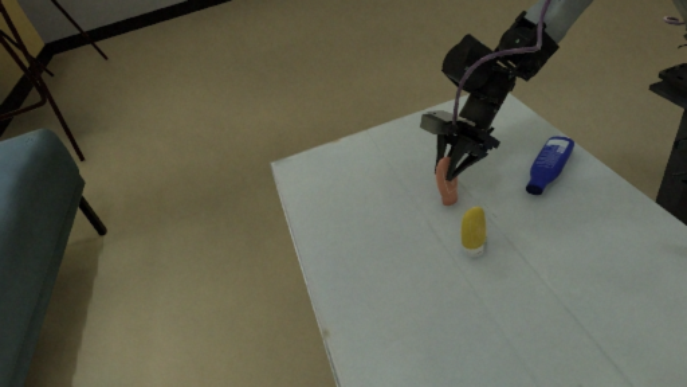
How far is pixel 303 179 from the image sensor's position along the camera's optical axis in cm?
102.3

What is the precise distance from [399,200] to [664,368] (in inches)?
19.16

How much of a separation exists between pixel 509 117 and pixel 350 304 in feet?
1.907

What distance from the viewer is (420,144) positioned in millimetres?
1031

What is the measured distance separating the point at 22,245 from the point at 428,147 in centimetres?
99.8

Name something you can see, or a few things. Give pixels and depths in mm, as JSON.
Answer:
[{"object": "orange-brown bottle", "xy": [443, 184], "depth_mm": 828}, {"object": "blue bottle", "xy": [544, 161], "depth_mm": 857}, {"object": "yellow bottle", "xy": [474, 247], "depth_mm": 748}]

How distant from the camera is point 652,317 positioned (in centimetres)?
62.9

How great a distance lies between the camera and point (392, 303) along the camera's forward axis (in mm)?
733

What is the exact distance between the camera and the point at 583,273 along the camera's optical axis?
27.64 inches

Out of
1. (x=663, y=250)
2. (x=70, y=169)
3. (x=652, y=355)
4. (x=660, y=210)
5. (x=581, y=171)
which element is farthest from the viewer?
(x=70, y=169)

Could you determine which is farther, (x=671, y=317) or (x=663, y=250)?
(x=663, y=250)

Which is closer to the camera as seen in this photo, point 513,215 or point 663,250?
point 663,250

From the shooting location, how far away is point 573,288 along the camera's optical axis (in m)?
0.687

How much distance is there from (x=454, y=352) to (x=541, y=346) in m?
0.118

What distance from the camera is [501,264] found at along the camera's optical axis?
746 millimetres

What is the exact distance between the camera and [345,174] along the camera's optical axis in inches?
39.64

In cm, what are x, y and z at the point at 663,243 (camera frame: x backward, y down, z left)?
(-71.2, 7.8, -49.4)

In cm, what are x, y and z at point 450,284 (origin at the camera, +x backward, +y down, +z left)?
(-73.7, 14.5, -17.1)
